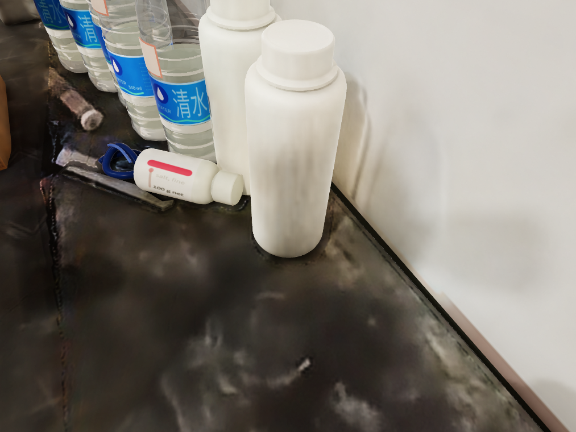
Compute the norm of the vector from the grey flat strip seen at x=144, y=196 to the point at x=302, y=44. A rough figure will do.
around 24 cm
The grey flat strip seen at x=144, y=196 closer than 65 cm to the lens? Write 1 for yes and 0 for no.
1
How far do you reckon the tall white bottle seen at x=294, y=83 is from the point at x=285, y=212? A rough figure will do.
around 10 cm
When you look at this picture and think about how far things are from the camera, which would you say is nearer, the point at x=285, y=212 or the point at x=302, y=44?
the point at x=302, y=44
